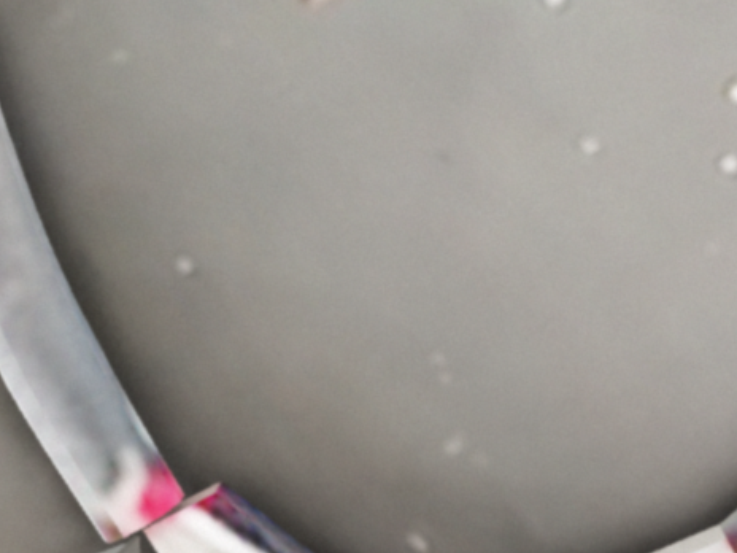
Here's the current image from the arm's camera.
The point at (88, 375) is at a depth of 0.177 m.
The depth of the point at (221, 520) is 0.181 m.
Along the camera's viewing axis, the point at (726, 539) is 0.175 m out.
The actual distance between the point at (100, 480) and the point at (19, 275) is close to 0.028 m.
From the lens, the point at (100, 480) is about 0.178 m away.
